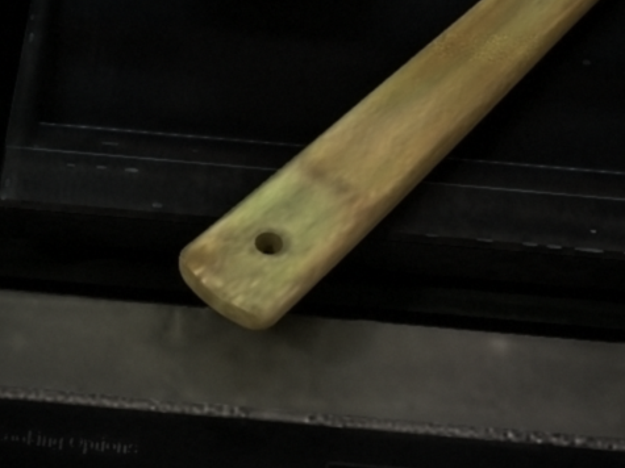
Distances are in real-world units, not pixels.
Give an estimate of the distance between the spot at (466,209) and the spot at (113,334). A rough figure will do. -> Around 3 inches.
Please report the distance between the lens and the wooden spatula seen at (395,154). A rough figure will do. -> It's about 21 inches away.
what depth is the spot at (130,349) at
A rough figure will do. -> Maybe 21 inches.
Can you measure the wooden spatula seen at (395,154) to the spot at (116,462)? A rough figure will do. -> That's roughly 4 inches.
